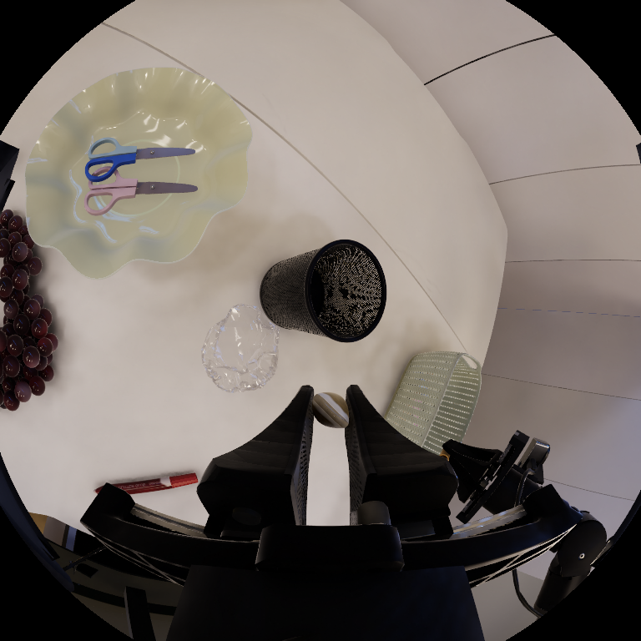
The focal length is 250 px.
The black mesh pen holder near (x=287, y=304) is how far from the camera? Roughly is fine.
about 8 inches
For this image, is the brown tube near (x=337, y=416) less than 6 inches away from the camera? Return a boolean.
true
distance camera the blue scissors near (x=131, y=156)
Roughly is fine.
about 6 inches
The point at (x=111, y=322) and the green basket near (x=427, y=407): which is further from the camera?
the green basket near (x=427, y=407)
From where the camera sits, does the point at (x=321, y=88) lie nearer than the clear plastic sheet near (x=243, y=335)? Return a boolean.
false
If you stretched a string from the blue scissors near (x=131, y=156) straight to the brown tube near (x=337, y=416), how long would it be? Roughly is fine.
about 11 inches
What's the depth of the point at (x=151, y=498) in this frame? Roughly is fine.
about 8 inches
